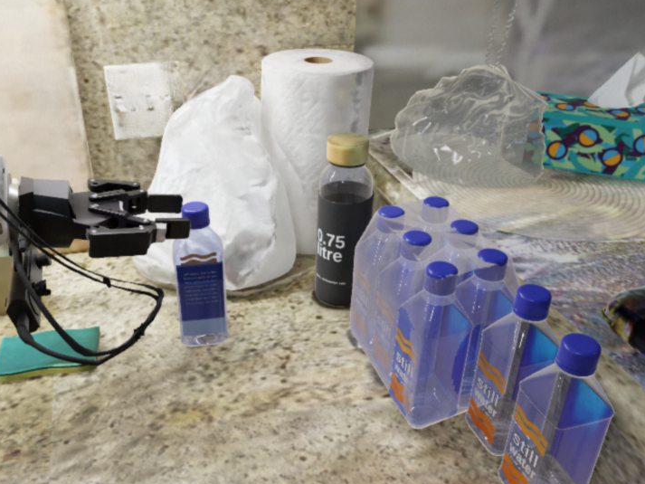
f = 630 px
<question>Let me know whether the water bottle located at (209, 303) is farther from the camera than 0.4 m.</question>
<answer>Yep.</answer>
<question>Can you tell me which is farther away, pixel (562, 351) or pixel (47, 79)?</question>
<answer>pixel (47, 79)</answer>
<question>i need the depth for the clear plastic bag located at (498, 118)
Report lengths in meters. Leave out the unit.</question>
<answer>0.920</answer>
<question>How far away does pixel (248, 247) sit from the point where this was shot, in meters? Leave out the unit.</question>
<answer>0.846</answer>
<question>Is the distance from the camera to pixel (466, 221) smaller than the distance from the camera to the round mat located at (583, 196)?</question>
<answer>Yep.</answer>
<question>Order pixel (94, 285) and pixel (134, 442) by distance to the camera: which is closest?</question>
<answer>pixel (134, 442)</answer>
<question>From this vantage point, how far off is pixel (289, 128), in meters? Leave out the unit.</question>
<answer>0.910</answer>
